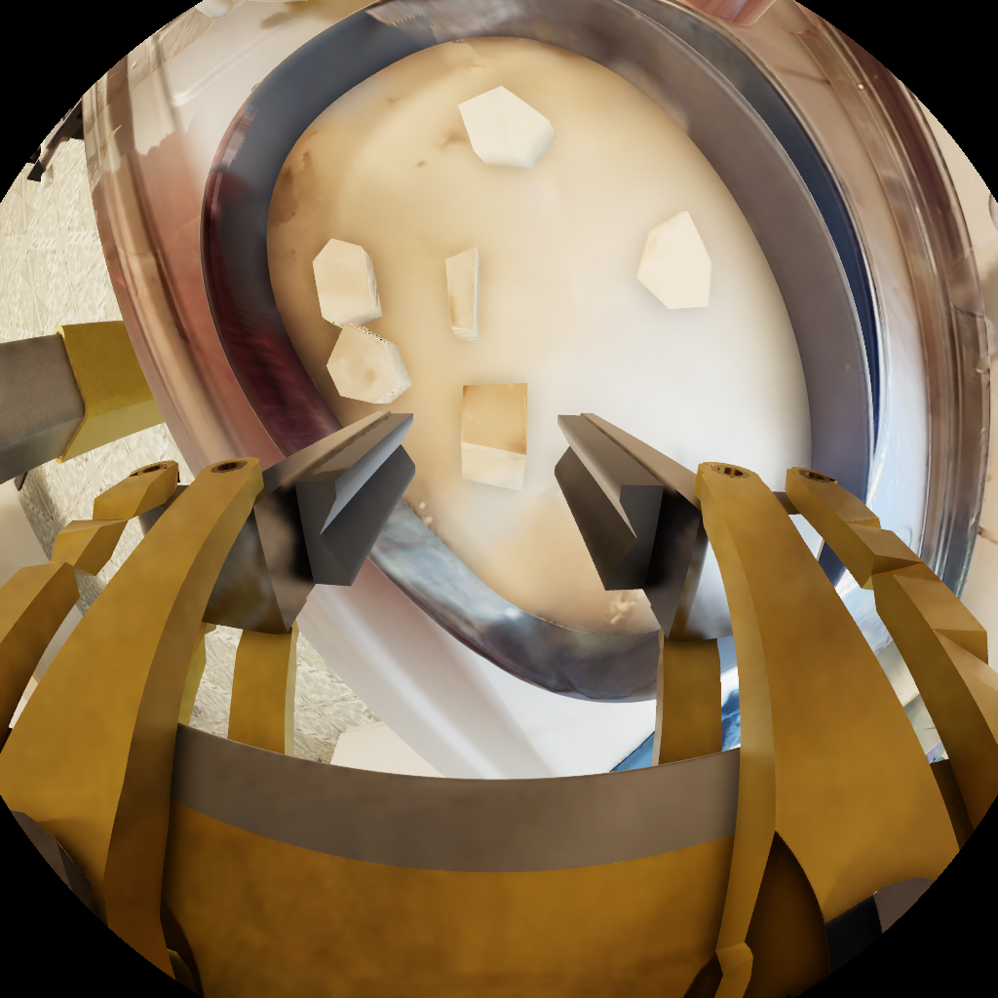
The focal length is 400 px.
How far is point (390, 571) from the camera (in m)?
0.163
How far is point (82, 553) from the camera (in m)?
0.025
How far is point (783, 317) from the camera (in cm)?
16.3
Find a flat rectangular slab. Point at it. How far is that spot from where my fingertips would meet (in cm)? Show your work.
Where the fingertips would meet: pixel (484, 442), depth ≈ 12.9 cm
Flat rectangular slab: pixel (490, 432), depth ≈ 16.9 cm
Ahead = object depth - fingertip depth = 16.9 - 12.9 = 4.0 cm
Right of the fingertips ≈ 0.1 cm
Down from the fingertips ≈ -1.0 cm
Total distance = √(ahead² + right² + down²) = √(4.0² + 0.1² + (-1.0)²) = 4.1 cm
